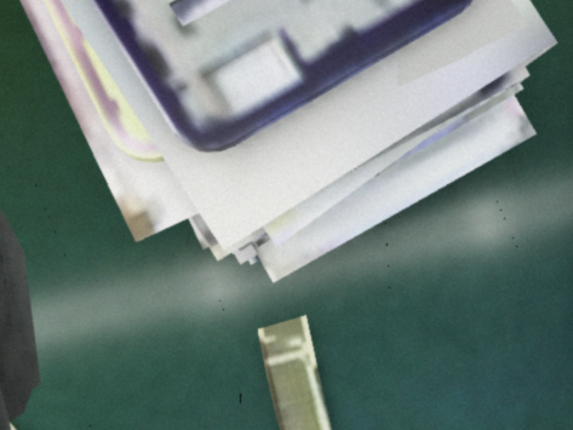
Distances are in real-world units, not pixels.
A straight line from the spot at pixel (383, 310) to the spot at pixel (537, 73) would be 11.0 cm long.
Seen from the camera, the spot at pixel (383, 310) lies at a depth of 25.2 cm.
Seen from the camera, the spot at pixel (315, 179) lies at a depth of 14.4 cm.
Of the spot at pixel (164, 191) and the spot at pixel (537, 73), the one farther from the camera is the spot at pixel (537, 73).
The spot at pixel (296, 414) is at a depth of 25.1 cm.
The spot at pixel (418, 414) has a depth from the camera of 24.8 cm.
